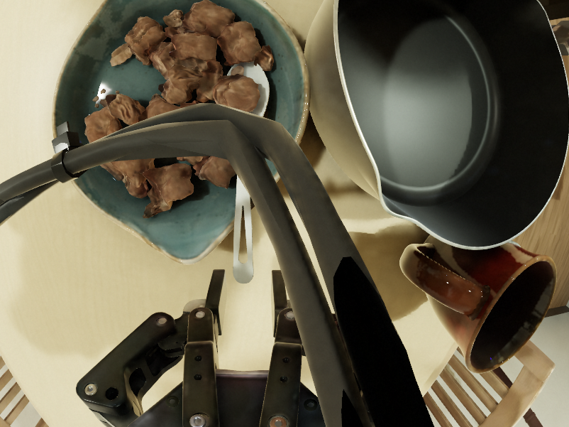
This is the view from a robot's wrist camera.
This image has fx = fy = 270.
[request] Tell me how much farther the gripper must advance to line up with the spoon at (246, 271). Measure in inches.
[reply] 0.3 inches
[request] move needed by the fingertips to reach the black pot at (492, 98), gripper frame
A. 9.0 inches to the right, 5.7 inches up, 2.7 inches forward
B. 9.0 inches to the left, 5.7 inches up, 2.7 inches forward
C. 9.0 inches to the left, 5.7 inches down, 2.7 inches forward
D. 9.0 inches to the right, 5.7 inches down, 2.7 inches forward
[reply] A. 9.0 inches to the right, 5.7 inches up, 2.7 inches forward
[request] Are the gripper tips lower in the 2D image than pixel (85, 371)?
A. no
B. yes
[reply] A. no
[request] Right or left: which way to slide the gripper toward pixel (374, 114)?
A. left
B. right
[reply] B. right
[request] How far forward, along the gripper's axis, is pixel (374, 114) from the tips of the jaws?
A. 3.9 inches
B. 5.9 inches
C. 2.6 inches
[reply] C. 2.6 inches
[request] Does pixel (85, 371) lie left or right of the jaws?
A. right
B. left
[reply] B. left
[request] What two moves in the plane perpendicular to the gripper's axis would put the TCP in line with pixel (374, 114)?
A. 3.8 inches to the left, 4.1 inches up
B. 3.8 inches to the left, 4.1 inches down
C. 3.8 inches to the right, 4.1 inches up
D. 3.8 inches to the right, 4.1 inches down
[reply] C. 3.8 inches to the right, 4.1 inches up
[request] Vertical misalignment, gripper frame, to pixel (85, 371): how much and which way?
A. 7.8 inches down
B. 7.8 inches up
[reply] A. 7.8 inches down
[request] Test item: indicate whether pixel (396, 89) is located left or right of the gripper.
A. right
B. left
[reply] A. right
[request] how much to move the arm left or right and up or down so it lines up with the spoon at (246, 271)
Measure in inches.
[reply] 0.1 inches to the left, 0.1 inches up
